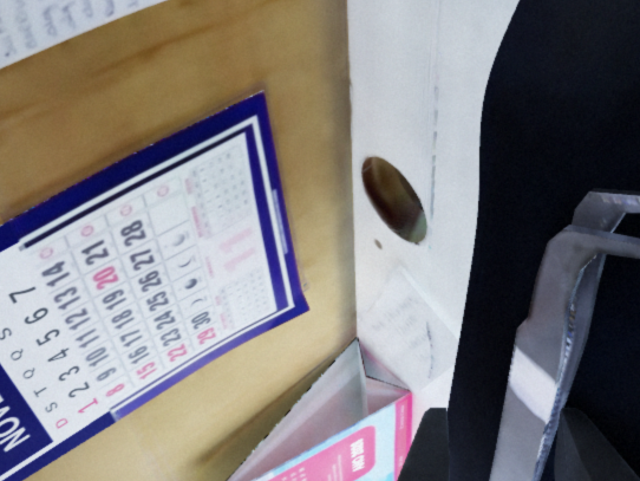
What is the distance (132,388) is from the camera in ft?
1.61

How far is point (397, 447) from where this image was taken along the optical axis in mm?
680

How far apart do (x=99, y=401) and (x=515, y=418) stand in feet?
1.24

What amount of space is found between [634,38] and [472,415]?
10.1cm

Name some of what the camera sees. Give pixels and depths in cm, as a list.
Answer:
- silver tweezers (559,294): 10.1 cm
- wall calendar (66,325): 41.9 cm
- desk calendar (322,469): 63.7 cm

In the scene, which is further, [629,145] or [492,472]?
[492,472]

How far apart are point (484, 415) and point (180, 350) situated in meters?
0.35

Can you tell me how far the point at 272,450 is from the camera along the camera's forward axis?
0.63 meters

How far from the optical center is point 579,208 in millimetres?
98

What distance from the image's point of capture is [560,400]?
12.7 cm

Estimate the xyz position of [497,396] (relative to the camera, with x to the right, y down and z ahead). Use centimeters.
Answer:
(3.2, 2.8, 14.8)

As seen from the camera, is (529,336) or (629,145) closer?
(629,145)

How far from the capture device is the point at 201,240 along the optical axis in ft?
1.43

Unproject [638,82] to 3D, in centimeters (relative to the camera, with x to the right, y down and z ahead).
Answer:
(3.2, -1.6, 8.1)

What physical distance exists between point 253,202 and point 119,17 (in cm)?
13.8

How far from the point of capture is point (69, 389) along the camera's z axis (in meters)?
0.46

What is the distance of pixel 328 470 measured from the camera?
644 millimetres

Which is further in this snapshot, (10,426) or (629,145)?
(10,426)
